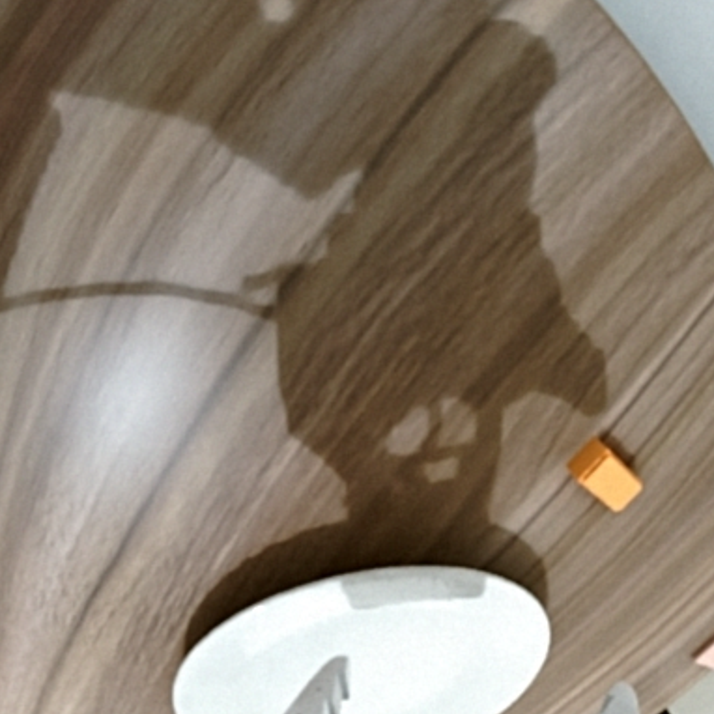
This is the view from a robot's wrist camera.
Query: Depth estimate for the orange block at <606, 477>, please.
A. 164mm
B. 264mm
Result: A. 164mm
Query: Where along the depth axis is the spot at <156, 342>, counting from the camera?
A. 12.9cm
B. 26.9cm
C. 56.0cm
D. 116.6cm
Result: A. 12.9cm
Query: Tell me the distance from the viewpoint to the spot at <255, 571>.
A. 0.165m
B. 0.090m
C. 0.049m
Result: A. 0.165m
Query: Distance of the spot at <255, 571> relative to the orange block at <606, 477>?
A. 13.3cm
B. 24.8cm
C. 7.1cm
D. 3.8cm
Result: A. 13.3cm
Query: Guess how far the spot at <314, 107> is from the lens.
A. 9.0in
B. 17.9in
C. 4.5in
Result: C. 4.5in
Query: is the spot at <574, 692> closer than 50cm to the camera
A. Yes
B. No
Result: A. Yes
